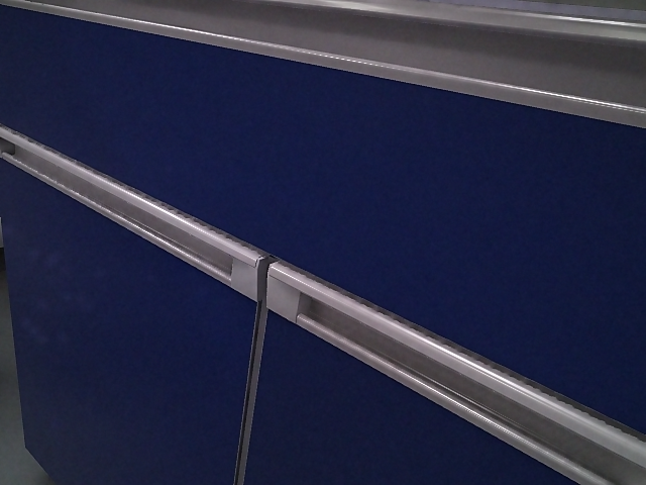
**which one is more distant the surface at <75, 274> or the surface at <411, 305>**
The surface at <75, 274>

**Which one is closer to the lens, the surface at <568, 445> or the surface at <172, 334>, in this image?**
The surface at <568, 445>

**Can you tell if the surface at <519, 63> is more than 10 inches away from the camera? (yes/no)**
No

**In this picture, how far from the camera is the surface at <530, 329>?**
About 7.8 inches

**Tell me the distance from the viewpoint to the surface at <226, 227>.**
About 11.8 inches

